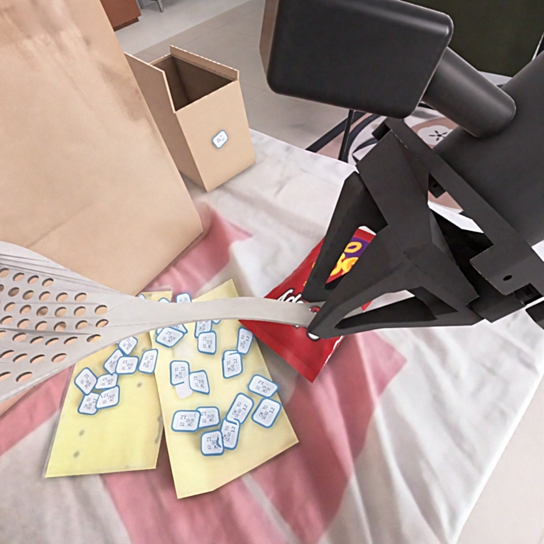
the point at 536,63 depth estimate = 4.0 inches
the point at 188,118 camera distance = 16.6 inches
more distant of the light grey slotted strainer seen at 132,311 / the yellow sticker sheet seen at 206,426 = The yellow sticker sheet
camera proximity the point at 243,432 vs the point at 459,180 = The point at 459,180
the point at 162,412 observed depth = 12.2 inches
measured depth of the point at 284,353 = 12.3 inches
the point at 243,432 to the light grey slotted strainer seen at 132,311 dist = 7.3 inches
